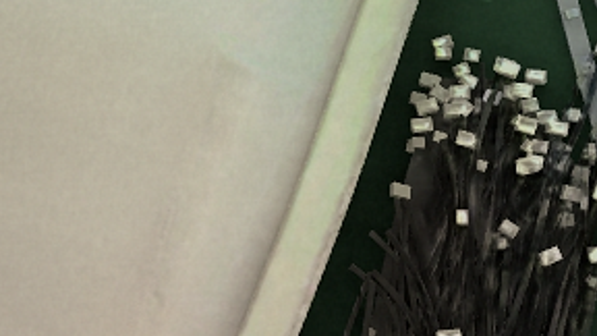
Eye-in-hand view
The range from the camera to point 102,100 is 299 millimetres.
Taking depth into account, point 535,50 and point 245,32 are 137 millimetres apart.
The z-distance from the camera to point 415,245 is 294 millimetres.
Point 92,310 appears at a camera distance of 284 millimetres.
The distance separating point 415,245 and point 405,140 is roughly 52 millimetres.
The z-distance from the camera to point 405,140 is 319 millimetres.
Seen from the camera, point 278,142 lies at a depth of 299 millimetres.
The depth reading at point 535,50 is 328 millimetres.
